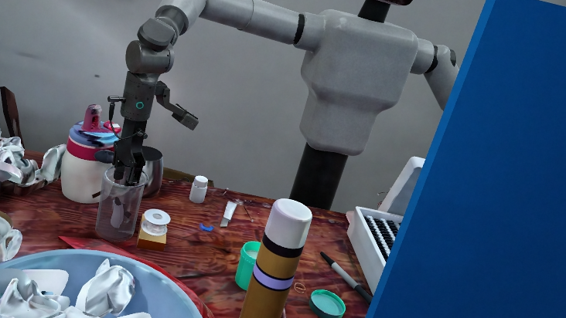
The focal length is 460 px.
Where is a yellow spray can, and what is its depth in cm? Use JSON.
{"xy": [273, 282], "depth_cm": 72.1}
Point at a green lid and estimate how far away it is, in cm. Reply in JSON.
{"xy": [331, 308], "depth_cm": 87.0}
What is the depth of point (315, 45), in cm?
123.7
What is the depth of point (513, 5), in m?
0.567
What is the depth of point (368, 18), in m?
1.237
